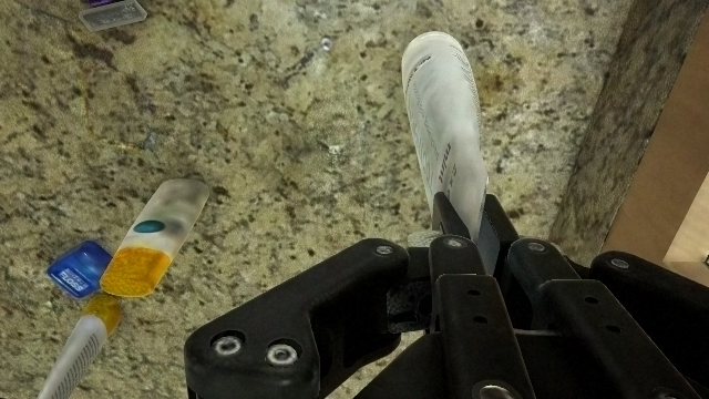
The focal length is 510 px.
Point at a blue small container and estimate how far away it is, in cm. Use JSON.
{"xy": [80, 273], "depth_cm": 44.7}
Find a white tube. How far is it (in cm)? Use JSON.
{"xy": [81, 360], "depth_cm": 42.9}
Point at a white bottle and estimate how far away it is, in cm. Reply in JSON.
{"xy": [173, 196], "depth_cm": 38.9}
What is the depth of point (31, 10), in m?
0.351
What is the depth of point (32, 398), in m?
0.569
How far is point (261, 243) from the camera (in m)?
0.443
